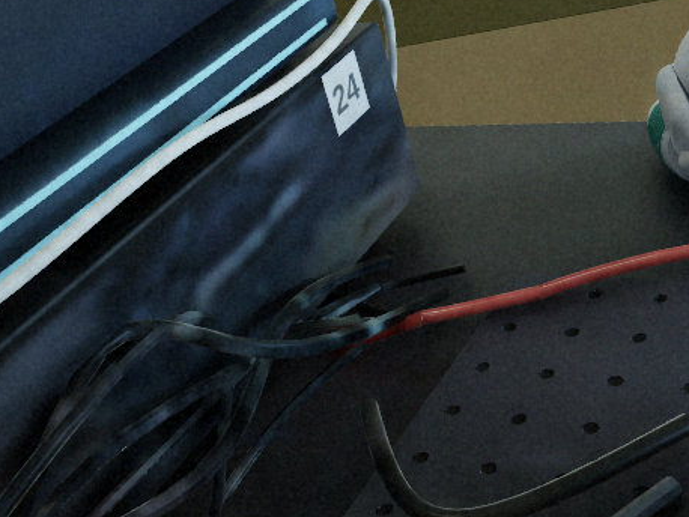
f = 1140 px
### When you look at this photo, can you tell me which of the two, the surface at x=313, y=304 or the surface at x=94, y=3, is positioned farther away from the camera that took it?
The surface at x=313, y=304

### Say the depth of the surface at x=435, y=468.
Roughly 14.8 inches

### Estimate depth: the surface at x=261, y=53.
Roughly 18.1 inches

### The surface at x=641, y=0 and the surface at x=611, y=417: which of them is farther from the lens?
The surface at x=641, y=0

